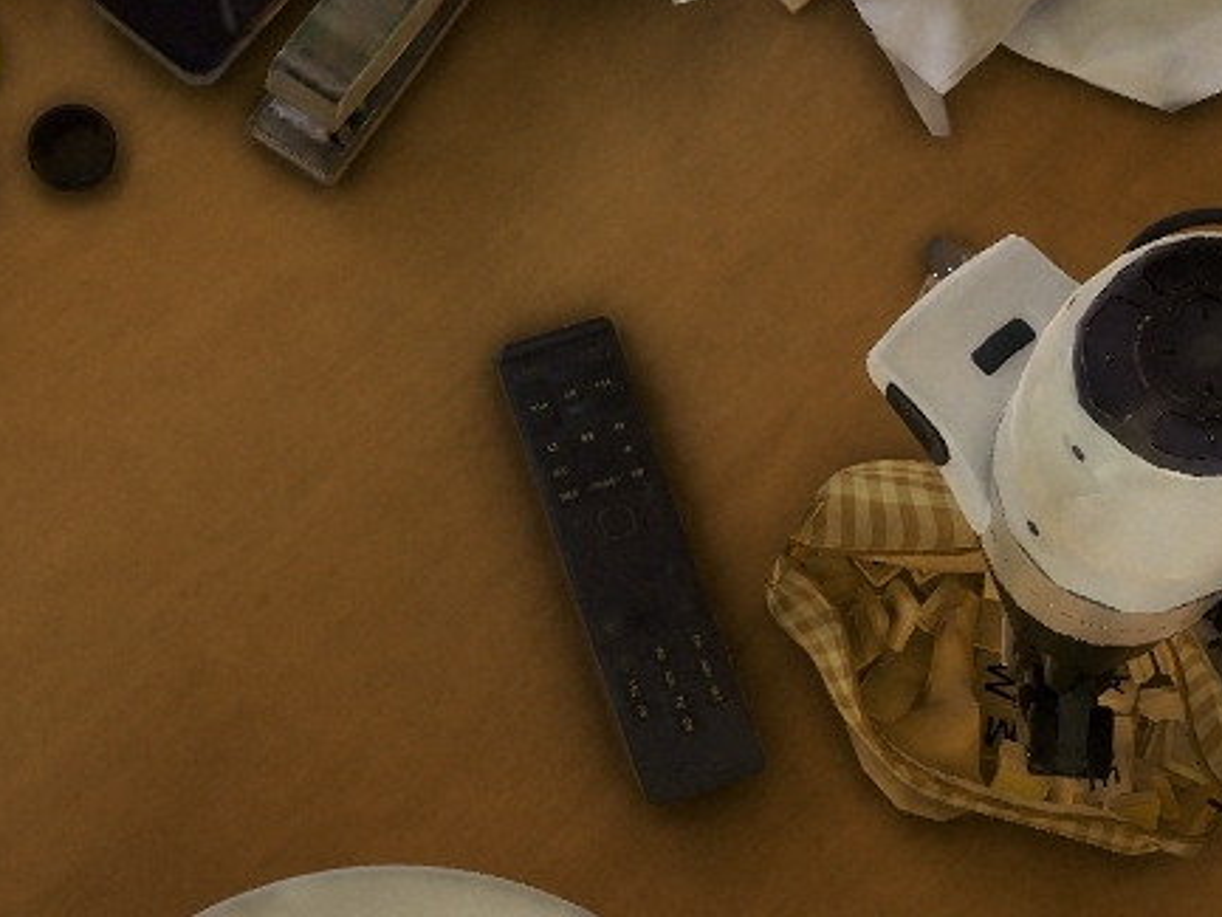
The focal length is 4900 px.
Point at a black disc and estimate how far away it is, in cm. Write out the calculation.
Position in the image: (83, 145)
Edge pixels: (28, 148), (117, 148)
Span in the image = 117 − 28 = 89 px
True span ≈ 3.2 cm
Distance = focal length × true span ÷ span in the image = 4900 × 3.2 ÷ 89 = 176.2 cm
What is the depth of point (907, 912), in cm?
171.6
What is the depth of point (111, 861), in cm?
169.5
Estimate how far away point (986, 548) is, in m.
1.507
